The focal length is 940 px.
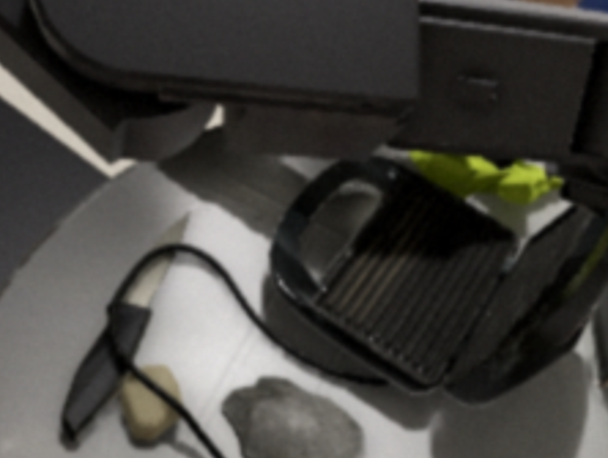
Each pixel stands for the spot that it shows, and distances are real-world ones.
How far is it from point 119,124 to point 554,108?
22.2cm

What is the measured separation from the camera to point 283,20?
424 mm

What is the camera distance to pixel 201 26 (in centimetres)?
41.5

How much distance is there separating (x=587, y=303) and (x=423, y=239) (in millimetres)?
260

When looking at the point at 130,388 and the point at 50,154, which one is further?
the point at 50,154

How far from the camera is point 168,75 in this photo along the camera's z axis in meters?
0.41

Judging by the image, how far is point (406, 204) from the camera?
92.8 centimetres

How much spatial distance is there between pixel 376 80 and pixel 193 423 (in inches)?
16.21

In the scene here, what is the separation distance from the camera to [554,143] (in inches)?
19.68

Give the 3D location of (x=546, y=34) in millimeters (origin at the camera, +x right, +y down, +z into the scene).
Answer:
(124, -99, 480)

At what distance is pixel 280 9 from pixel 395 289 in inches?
18.54

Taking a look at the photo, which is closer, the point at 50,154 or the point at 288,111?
the point at 288,111

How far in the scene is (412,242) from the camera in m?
0.90

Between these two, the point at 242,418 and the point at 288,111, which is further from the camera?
the point at 242,418

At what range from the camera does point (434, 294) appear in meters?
0.87

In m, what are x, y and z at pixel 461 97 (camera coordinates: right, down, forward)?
(0.080, -0.066, 0.477)

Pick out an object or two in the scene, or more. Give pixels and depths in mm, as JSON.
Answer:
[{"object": "black sandwich grill", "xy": [453, 283], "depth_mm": 881}]

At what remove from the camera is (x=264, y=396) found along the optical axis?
0.80 m
